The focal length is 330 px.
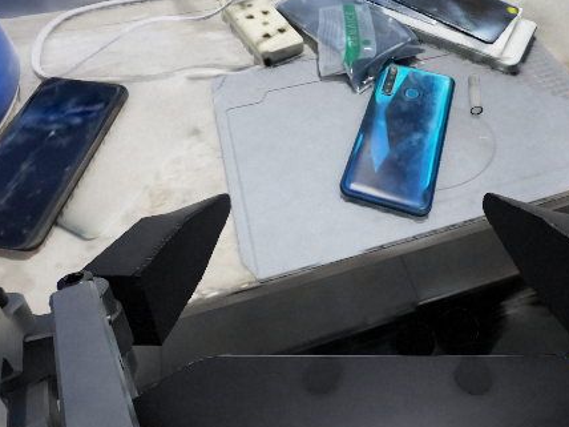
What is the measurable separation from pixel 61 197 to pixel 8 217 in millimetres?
38

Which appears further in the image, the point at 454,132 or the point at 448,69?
the point at 448,69

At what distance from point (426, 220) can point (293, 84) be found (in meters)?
0.189

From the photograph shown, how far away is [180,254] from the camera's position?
0.090 meters

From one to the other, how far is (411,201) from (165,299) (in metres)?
0.210

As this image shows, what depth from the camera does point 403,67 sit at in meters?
0.313

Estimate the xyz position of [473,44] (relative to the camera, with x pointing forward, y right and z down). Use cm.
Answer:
(30.8, 19.7, -17.5)

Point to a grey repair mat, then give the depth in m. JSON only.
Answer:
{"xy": [286, 190], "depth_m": 0.275}

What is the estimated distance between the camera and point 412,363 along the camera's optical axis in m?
0.044

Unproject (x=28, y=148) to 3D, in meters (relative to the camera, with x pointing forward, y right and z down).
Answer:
(0.319, -0.215, -0.057)

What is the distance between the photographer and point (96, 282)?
0.227 ft

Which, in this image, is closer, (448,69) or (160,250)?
(160,250)

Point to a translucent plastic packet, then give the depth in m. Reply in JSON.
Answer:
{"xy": [348, 49], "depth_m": 0.314}

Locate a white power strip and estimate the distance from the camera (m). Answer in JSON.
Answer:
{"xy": [269, 29], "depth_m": 0.350}

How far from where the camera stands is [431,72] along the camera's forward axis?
1.005ft

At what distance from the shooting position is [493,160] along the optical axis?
263mm

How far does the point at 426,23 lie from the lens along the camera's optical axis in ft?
1.062

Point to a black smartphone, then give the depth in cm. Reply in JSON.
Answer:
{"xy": [20, 190], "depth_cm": 29.9}

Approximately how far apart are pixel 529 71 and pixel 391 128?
17.6 centimetres

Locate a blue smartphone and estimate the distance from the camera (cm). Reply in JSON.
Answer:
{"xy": [415, 115], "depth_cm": 28.4}

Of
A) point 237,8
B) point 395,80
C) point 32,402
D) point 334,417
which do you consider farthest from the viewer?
point 237,8

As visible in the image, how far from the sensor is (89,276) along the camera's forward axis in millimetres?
67
